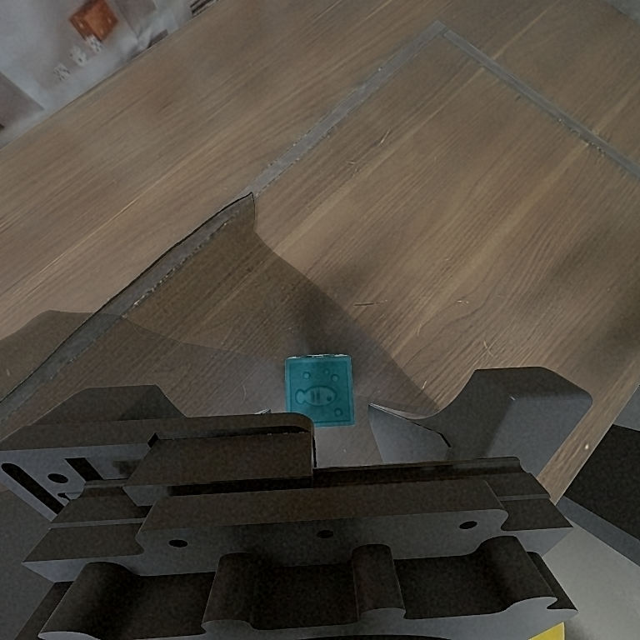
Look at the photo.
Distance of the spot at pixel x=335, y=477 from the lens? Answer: Its depth is about 3.7 cm.
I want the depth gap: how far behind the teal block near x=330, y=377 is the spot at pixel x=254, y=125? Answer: Estimated 10.0 cm.
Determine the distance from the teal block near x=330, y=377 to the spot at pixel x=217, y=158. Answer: My estimate is 30.0 cm.
